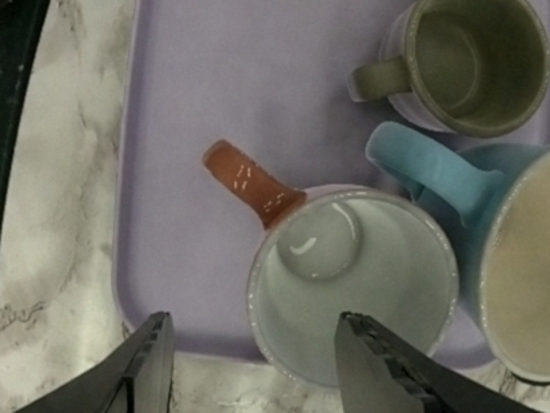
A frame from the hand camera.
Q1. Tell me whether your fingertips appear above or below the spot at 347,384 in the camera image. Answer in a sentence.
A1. The fingertips appear above the spot at 347,384 in the camera image.

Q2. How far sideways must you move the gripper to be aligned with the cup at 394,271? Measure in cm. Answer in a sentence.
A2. I need to move sideways to line up with the cup at 394,271, and the move is 5.4 centimeters to the right.

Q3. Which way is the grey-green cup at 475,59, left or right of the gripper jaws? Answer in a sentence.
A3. With respect to the fingers, the grey-green cup at 475,59 is located on the right.

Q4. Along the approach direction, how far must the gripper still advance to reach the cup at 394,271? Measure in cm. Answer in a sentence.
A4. The approach-axis offset between the TCP and the cup at 394,271 is 5.6 centimeters.

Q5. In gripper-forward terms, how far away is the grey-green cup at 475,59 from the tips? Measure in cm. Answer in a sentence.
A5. In the pointing direction, the distance still to close between the jaws and the grey-green cup at 475,59 is 14.2 centimeters.

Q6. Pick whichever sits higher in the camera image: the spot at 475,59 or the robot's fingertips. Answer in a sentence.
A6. In the camera image, the spot at 475,59 appears higher than the robot's fingertips.

